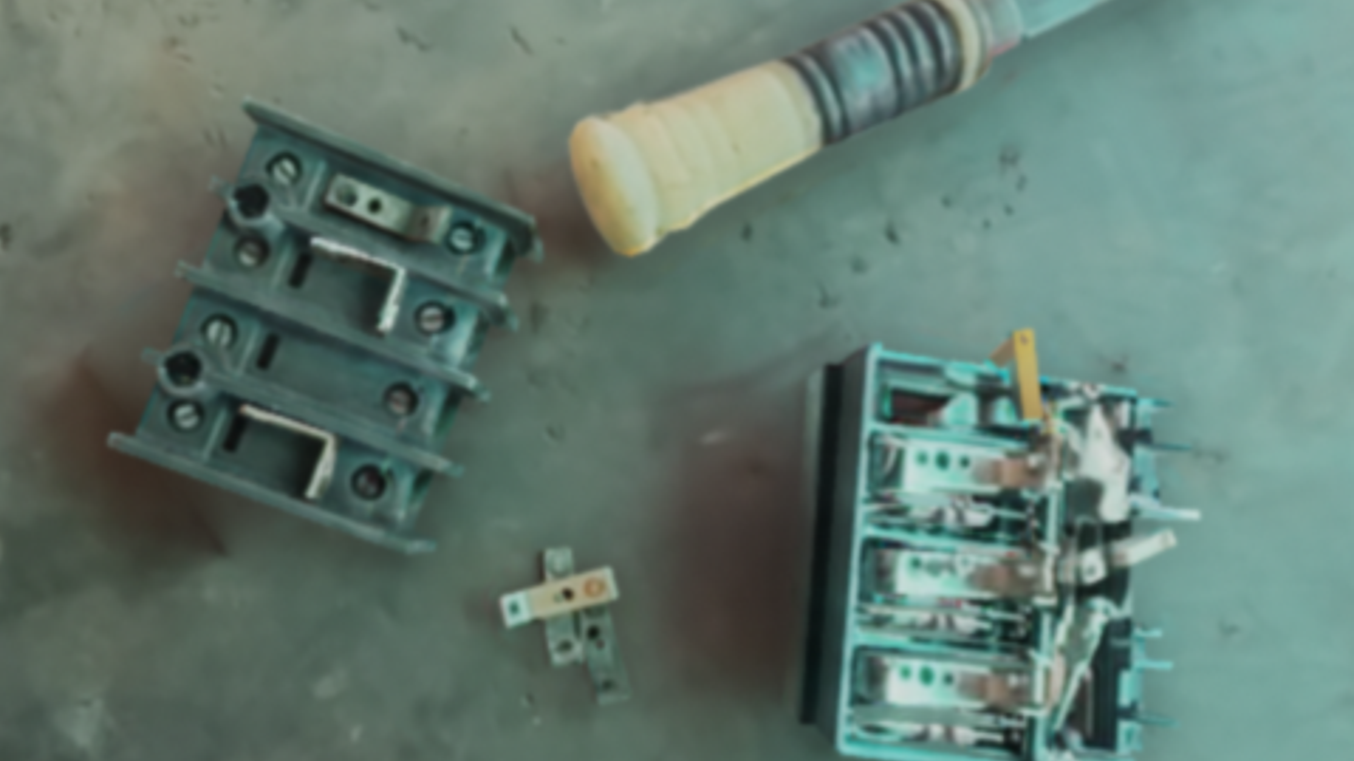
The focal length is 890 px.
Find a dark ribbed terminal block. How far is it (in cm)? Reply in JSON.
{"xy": [397, 391], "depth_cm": 21.1}
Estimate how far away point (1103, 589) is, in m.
0.20
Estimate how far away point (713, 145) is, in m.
0.21
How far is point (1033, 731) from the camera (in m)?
0.18
